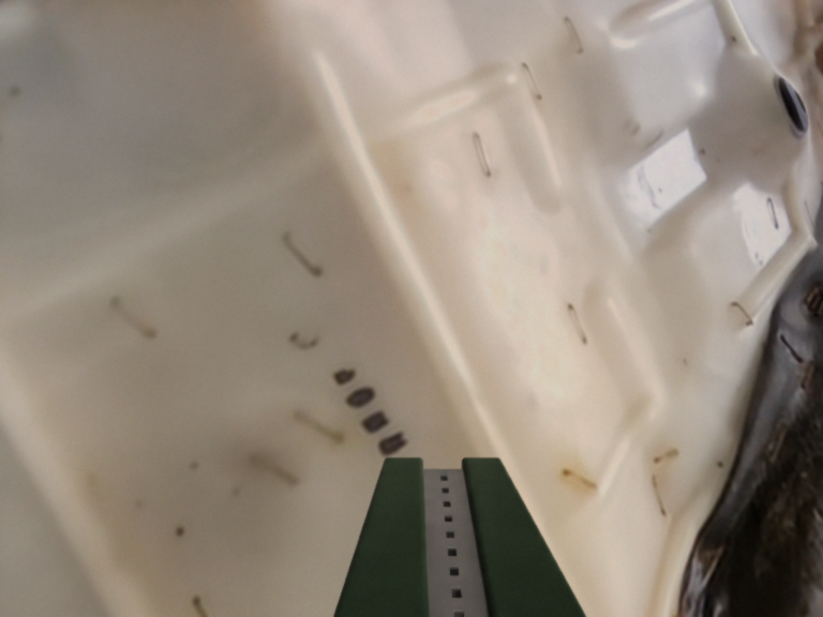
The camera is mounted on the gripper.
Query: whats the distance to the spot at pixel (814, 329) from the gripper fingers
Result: ~0.181 m
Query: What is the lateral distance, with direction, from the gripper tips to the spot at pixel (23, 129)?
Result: 0.063 m left
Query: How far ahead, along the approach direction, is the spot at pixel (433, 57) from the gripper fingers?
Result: ~0.071 m
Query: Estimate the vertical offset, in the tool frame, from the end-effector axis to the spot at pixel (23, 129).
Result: 0.053 m up
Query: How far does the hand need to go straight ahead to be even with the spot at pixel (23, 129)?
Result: ~0.037 m
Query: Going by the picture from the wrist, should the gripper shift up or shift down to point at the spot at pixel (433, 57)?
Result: up
